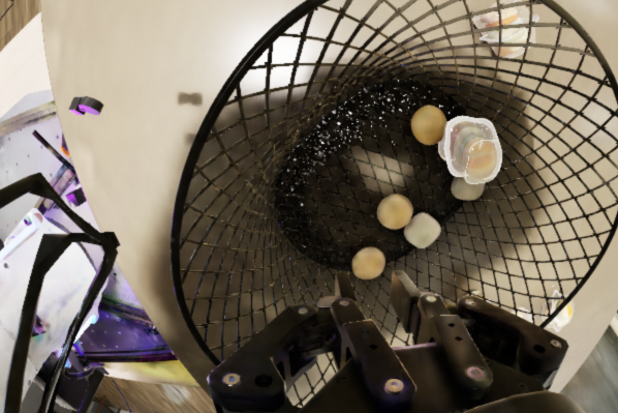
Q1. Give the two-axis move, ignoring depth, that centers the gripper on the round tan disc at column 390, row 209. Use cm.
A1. right by 1.4 and up by 4.5

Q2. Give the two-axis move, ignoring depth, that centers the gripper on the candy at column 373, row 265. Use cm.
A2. right by 0.9 and up by 0.3

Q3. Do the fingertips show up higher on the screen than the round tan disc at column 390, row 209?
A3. no

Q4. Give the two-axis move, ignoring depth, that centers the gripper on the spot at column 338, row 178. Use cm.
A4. left by 1.8 and up by 6.3

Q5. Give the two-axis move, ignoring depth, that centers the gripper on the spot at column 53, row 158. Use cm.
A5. left by 35.7 and up by 10.9

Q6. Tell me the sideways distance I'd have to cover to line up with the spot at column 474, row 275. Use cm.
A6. right by 10.5

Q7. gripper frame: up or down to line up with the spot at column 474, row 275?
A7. down

